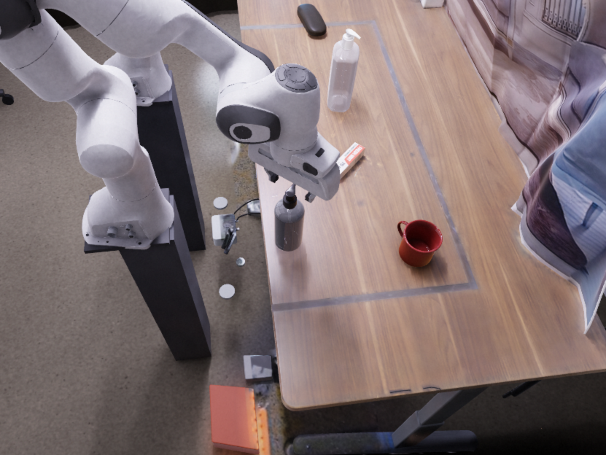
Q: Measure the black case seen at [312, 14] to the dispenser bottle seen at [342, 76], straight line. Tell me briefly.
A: Around 0.44 metres, point to point.
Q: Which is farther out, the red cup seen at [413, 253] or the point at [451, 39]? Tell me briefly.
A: The point at [451, 39] is the farther one.
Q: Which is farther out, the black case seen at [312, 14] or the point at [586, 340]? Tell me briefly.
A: Looks like the black case seen at [312, 14].
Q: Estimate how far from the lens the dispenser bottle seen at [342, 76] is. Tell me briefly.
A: 1.36 metres or so.
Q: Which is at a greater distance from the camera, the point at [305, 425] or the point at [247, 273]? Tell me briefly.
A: The point at [247, 273] lies farther out.
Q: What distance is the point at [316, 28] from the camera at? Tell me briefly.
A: Roughly 1.65 metres from the viewpoint.
